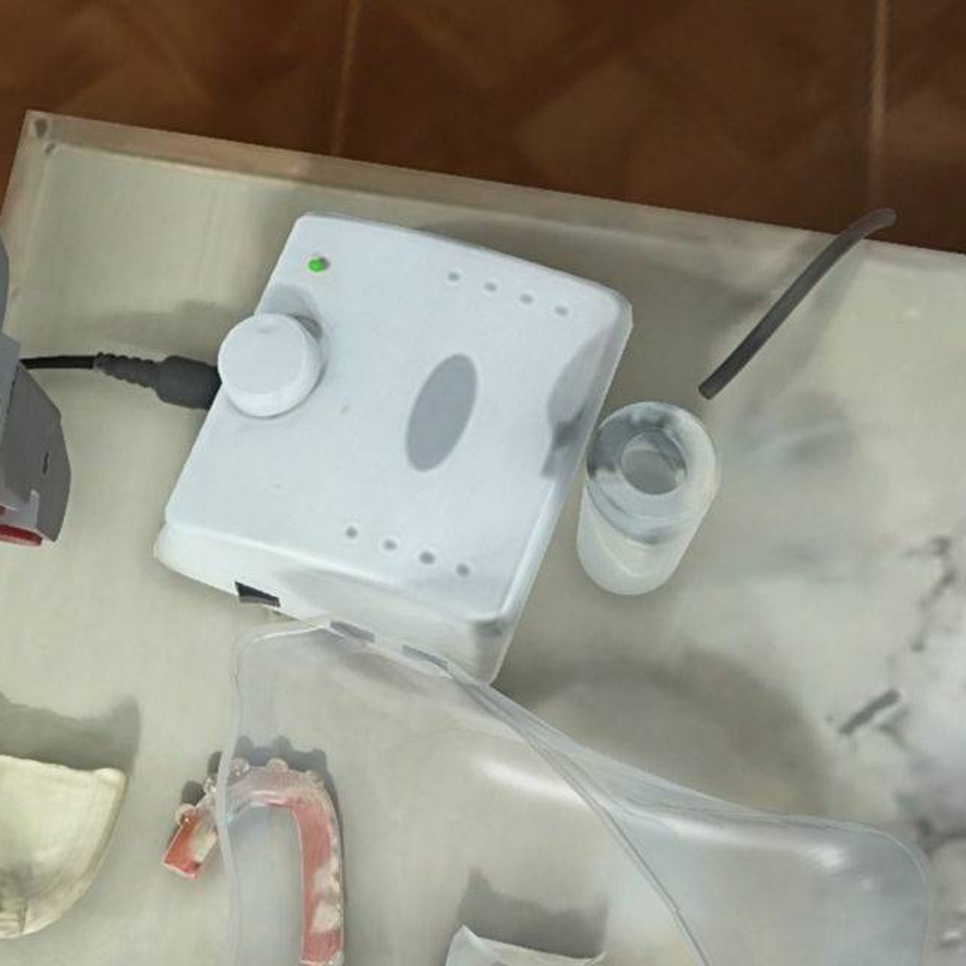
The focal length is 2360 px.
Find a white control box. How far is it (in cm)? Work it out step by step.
Pixel: (430, 394)
Edges: (220, 374), (567, 494)
Size in the image = sqrt((567 - 220)**2 + (494 - 374)**2) = 367 px
True size ~ 11.2 cm
Distance = focal length * true size / size in the image = 2360 * 11.2 / 367 = 72.0 cm
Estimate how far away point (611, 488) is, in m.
0.696
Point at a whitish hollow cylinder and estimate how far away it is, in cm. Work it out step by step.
Pixel: (644, 517)
Edges: (582, 491), (708, 506)
Size in the image = sqrt((708 - 582)**2 + (506 - 491)**2) = 127 px
True size ~ 4.0 cm
Distance = focal length * true size / size in the image = 2360 * 4.0 / 127 = 74.3 cm
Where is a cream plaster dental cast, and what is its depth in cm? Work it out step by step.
Pixel: (40, 858)
Edges: (11, 937), (39, 762)
Size in the image = sqrt((39 - 11)**2 + (937 - 762)**2) = 177 px
True size ~ 5.6 cm
Distance = focal length * true size / size in the image = 2360 * 5.6 / 177 = 74.7 cm
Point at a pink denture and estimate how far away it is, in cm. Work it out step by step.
Pixel: (192, 830)
Edges: (184, 875), (213, 772)
Size in the image = sqrt((213 - 184)**2 + (875 - 772)**2) = 107 px
True size ~ 3.3 cm
Distance = focal length * true size / size in the image = 2360 * 3.3 / 107 = 72.8 cm
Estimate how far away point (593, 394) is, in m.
0.714
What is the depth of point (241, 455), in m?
0.721
